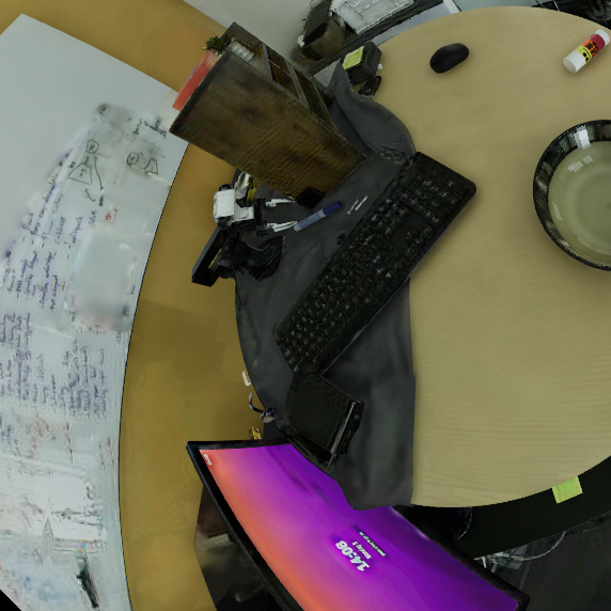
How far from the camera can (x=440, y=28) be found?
511mm

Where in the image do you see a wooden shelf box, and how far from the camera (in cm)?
[253,102], 45.0 cm

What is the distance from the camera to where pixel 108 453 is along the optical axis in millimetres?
1066

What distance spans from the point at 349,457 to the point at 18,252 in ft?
4.230

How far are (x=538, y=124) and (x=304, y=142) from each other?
40.9cm

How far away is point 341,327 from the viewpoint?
517 millimetres

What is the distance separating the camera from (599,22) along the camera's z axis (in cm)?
61.8

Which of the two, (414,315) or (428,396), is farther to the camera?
(414,315)

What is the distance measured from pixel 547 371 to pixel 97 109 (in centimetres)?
170.0

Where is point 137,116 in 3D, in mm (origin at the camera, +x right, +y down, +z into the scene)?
(-810, -835, 1165)

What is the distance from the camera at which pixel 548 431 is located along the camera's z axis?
27.4 cm

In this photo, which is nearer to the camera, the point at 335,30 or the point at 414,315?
the point at 414,315

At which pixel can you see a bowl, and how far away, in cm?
(599, 207), 25.4 cm

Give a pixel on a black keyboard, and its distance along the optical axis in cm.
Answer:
(344,278), 53.2 cm

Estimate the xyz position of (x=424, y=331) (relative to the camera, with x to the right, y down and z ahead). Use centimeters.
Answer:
(16.7, 3.9, 43.0)

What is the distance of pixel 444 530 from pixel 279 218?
0.773 metres

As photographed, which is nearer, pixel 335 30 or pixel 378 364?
pixel 378 364

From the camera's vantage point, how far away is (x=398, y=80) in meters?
0.577

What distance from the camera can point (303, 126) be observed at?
50.8cm

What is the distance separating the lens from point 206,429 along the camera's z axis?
1400 millimetres
